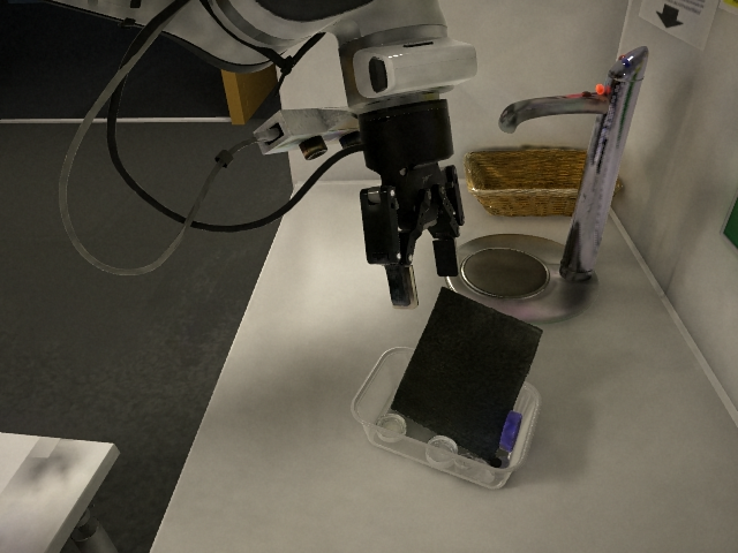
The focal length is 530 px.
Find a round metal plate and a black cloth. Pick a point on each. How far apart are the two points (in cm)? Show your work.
Round metal plate: at (524, 280), depth ≈ 75.6 cm
Black cloth: at (475, 356), depth ≈ 55.6 cm
Gap across the image ≈ 13.4 cm
Depth gap = 75.6 − 55.6 = 20.0 cm
Distance = √(gap across the image² + depth gap²) = √(13.4² + 20.0²) = 24.1 cm
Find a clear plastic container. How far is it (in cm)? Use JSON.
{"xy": [391, 375], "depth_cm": 59.9}
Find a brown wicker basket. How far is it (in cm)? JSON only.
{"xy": [488, 175], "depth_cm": 100.9}
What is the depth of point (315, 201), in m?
1.001
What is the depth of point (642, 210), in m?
0.794
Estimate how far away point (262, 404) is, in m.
0.605
